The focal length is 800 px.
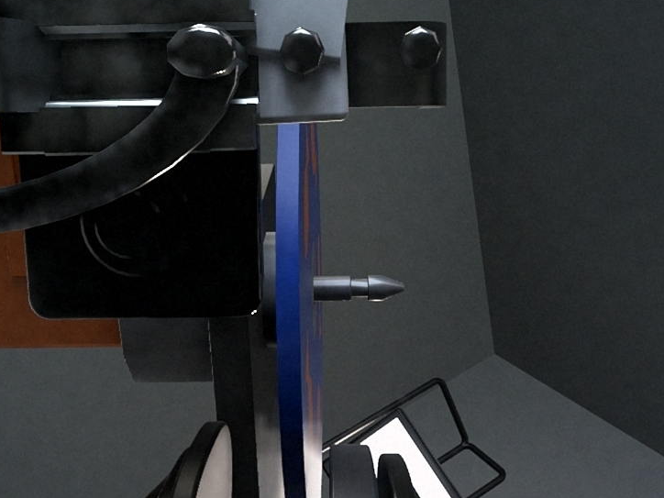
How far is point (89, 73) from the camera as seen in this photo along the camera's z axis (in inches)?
3.65

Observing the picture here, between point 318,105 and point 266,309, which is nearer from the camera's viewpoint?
point 318,105

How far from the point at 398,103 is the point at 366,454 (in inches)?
2.29

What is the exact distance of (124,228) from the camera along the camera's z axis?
91mm

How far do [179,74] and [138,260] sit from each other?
23mm

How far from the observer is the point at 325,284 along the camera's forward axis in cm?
19.1

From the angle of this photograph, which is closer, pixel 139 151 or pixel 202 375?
pixel 139 151

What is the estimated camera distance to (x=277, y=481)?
0.702 feet

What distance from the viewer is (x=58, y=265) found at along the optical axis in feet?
0.329

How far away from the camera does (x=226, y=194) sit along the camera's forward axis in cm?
9.9

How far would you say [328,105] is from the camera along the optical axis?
9.3 cm

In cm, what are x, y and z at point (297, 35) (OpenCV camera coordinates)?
(-0.4, -2.4, 8.9)

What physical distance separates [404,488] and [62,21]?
78mm

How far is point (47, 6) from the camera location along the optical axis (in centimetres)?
8.9

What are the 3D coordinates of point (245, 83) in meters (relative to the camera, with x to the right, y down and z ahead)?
(-0.010, -0.019, 0.093)

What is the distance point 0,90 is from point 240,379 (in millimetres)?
89

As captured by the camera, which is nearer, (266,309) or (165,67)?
(165,67)

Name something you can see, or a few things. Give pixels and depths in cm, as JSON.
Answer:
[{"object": "blue fish disc", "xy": [292, 310], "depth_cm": 13.4}]
